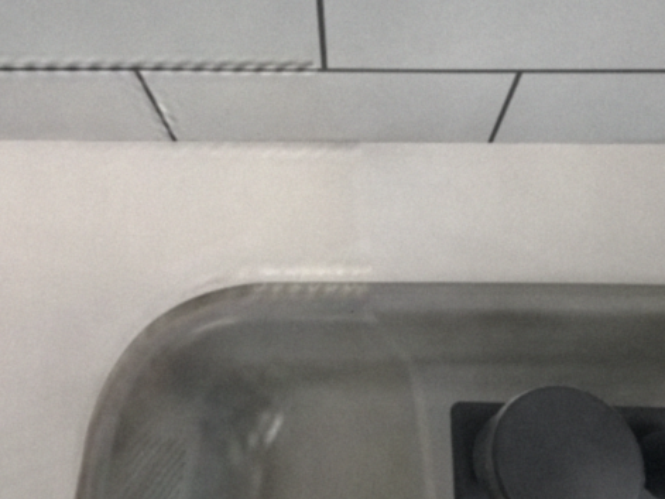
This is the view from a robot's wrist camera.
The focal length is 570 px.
pixel (429, 423) camera distance: 200 mm.
depth reading for pixel (123, 354): 153 mm.
pixel (280, 161) depth (from camera): 177 mm.
measured distance pixel (280, 161) to pixel (627, 412): 116 mm.
nearer of pixel (621, 211) and pixel (627, 412): Pixel (627, 412).
pixel (150, 263) distance to camera: 167 mm.
